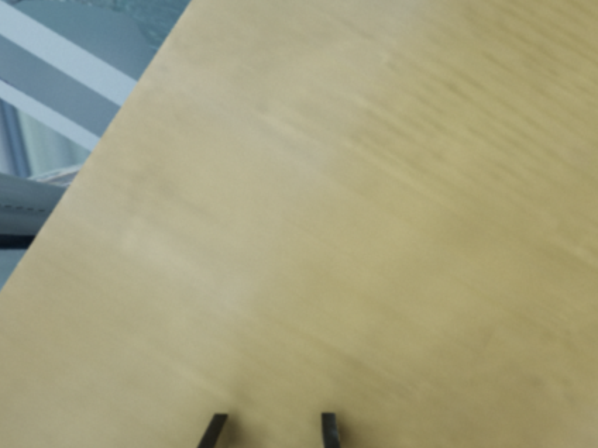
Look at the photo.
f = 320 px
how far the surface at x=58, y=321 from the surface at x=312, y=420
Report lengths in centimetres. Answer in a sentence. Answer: The actual distance between the surface at x=58, y=321 and the surface at x=312, y=420 is close to 14.1 centimetres.
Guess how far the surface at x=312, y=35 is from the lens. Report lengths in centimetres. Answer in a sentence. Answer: Relative to the camera, the surface at x=312, y=35 sits at a depth of 17.8 centimetres.
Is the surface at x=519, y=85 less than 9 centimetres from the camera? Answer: No
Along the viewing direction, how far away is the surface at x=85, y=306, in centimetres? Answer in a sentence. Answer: The distance between the lens and the surface at x=85, y=306 is 16.9 centimetres.
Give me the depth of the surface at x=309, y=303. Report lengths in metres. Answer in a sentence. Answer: The camera is separated from the surface at x=309, y=303 by 0.169 metres.
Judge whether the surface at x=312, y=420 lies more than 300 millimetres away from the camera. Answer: No
